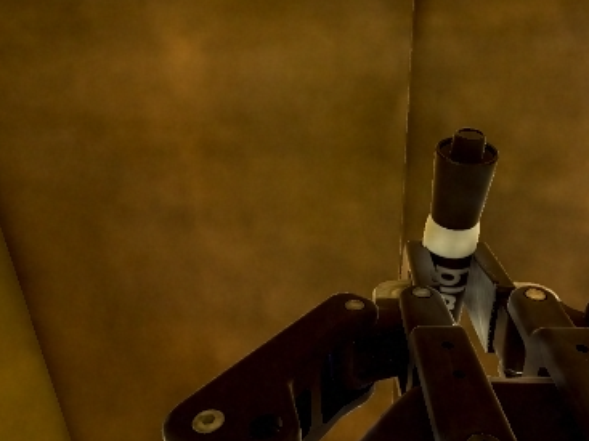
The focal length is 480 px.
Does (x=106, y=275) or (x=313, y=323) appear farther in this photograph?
(x=106, y=275)

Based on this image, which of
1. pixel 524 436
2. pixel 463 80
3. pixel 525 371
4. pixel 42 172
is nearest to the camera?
pixel 524 436

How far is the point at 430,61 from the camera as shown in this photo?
18.7cm

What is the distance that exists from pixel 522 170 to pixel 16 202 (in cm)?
21.9

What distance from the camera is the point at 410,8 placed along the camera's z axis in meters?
0.178

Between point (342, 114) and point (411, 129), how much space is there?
1.16 inches

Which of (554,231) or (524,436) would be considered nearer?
(524,436)

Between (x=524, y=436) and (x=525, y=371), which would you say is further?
(x=525, y=371)

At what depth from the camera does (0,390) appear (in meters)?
0.229

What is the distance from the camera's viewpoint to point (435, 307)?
4.50 inches

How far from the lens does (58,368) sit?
0.260 metres

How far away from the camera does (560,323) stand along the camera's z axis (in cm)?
10.3

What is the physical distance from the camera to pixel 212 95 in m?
0.200

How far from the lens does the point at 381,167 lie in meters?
0.201

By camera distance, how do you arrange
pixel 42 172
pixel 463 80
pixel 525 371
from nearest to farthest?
pixel 525 371, pixel 463 80, pixel 42 172

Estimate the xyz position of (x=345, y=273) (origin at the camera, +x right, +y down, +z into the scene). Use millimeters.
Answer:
(24, 25, 221)

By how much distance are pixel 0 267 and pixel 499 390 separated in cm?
22.3

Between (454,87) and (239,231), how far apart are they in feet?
0.360

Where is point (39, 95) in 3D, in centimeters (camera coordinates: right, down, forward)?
(-9.9, -4.9, 20.9)

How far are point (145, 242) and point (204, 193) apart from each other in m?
0.038

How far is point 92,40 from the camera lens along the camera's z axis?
0.651ft

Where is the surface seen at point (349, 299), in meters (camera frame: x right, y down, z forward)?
(0.014, 0.020, 0.119)

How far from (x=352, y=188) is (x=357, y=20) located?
6.5cm
